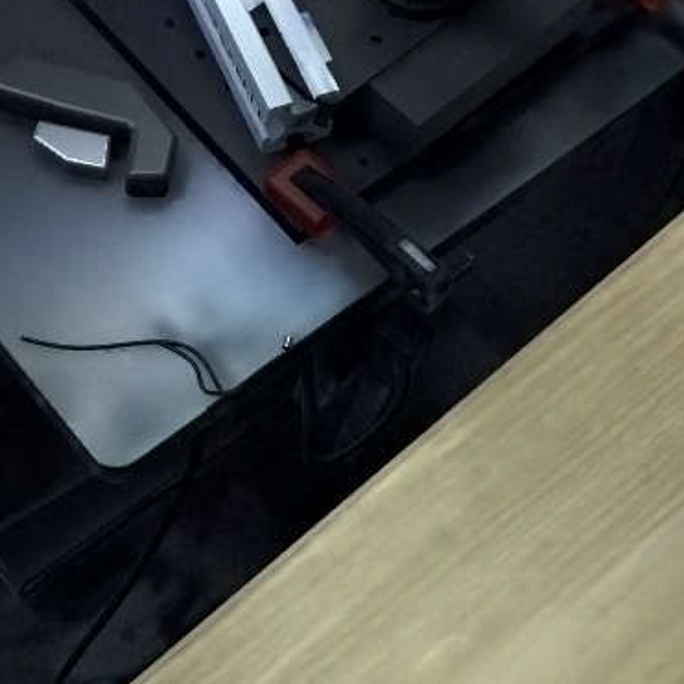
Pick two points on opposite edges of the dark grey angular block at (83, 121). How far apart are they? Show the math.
True span ≈ 5.4 cm
Edge pixels: (65, 171), (101, 74)
Span in the image = √((101 − 65)² + (171 − 74)²) = 103 px
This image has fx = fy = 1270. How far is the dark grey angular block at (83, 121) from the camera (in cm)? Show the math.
Distance = focal length × true span ÷ span in the image = 1270 × 5.4 ÷ 103 = 66.6 cm
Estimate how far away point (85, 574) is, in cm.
128.1
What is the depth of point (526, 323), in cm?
146.0
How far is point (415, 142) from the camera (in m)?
0.633
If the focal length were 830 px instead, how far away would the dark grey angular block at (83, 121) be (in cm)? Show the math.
Distance = focal length × true span ÷ span in the image = 830 × 5.4 ÷ 103 = 43.5 cm
